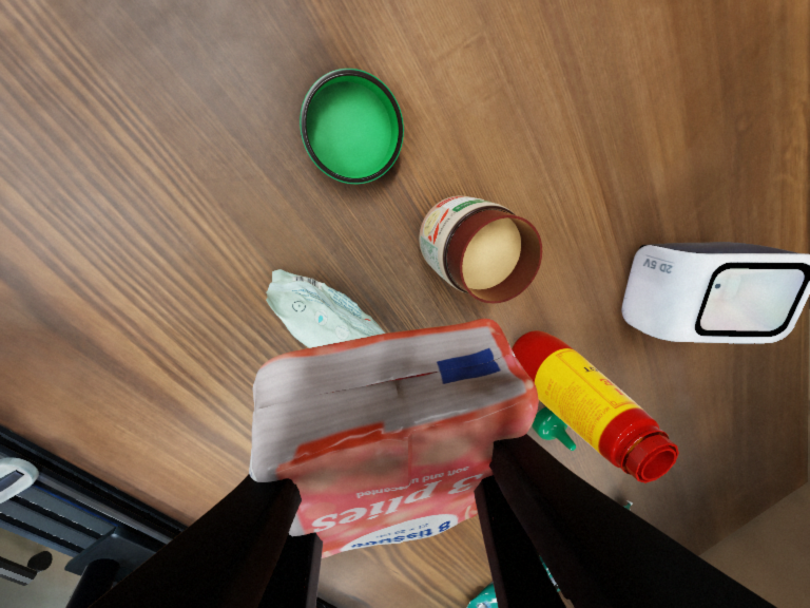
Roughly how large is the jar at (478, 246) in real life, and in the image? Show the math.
Real span ≈ 9.4 cm
Opposite edges: (424, 219), (535, 275)
Span in pixels = √((535 − 424)² + (275 − 219)²) = 124 px
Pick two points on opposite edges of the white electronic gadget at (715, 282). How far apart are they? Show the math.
Real span ≈ 9.8 cm
Opposite edges: (715, 241), (715, 343)
Span in pixels = 343 − 241 = 102 px
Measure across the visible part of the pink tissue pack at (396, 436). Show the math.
Real span ≈ 5.3 cm
Opposite edges: (250, 465), (536, 409)
Span in pixels = √((536 − 250)² + (465 − 409)²) = 291 px
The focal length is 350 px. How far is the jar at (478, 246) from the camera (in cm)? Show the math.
Depth = focal length × real span ÷ span in pixels = 350 × 9.4 ÷ 124 = 26.5 cm
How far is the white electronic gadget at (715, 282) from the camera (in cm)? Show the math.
Depth = focal length × real span ÷ span in pixels = 350 × 9.8 ÷ 102 = 33.6 cm
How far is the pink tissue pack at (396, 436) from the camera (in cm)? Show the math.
Depth = focal length × real span ÷ span in pixels = 350 × 5.3 ÷ 291 = 6.4 cm
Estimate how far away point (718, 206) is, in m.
0.37
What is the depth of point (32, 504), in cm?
28.1
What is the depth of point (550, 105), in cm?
28.2
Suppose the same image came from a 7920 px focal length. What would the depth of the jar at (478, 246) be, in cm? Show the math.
Depth = focal length × real span ÷ span in pixels = 7920 × 9.4 ÷ 124 = 600.4 cm
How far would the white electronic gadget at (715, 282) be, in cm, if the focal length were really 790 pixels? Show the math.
Depth = focal length × real span ÷ span in pixels = 790 × 9.8 ÷ 102 = 75.9 cm
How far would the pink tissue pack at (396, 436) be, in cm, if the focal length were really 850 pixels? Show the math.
Depth = focal length × real span ÷ span in pixels = 850 × 5.3 ÷ 291 = 15.5 cm
